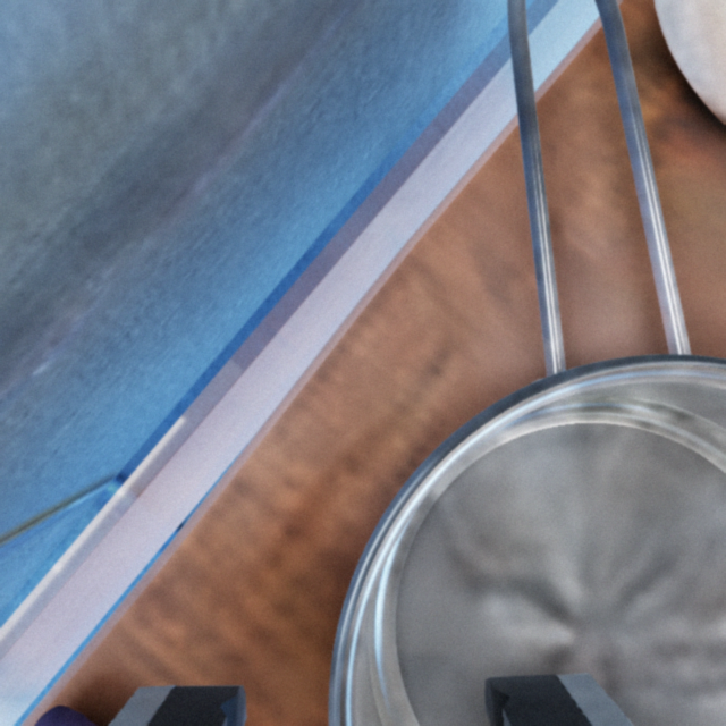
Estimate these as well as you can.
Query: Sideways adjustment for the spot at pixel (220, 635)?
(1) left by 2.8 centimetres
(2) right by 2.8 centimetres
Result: (1)
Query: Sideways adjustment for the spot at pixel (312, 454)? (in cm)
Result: left by 1.1 centimetres
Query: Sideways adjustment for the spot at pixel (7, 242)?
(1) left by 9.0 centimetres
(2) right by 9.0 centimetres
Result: (1)
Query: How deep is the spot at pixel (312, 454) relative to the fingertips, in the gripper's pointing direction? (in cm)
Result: 2.4 centimetres
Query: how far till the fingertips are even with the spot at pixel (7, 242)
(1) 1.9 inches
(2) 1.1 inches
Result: (1)
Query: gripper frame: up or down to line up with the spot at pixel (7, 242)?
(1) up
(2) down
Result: (1)
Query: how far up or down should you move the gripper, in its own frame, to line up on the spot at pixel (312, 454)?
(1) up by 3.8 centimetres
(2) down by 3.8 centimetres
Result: (1)
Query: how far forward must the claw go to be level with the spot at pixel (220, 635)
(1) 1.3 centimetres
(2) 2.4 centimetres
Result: (2)
